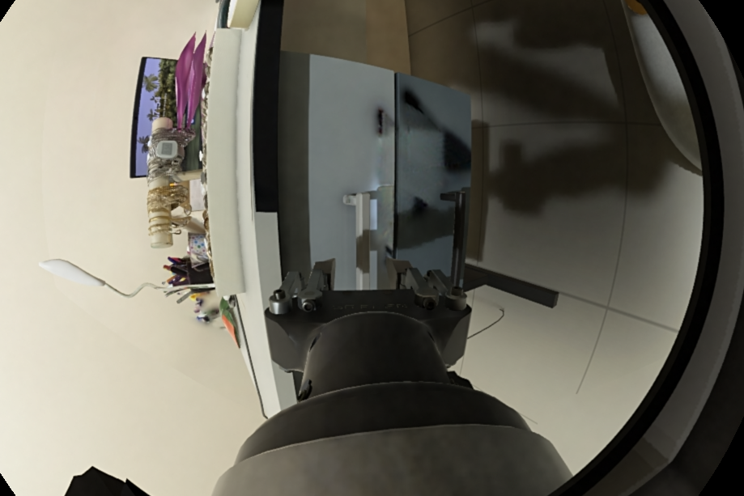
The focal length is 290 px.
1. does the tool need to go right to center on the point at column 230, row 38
no
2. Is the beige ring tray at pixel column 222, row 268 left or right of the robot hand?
left
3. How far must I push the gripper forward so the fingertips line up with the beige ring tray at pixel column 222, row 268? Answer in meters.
0.034m
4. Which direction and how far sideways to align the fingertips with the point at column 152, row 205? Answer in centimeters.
32.8cm to the left
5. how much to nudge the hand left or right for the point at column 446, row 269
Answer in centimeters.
11.1cm to the right
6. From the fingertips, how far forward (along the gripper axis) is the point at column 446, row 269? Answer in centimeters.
10.4cm
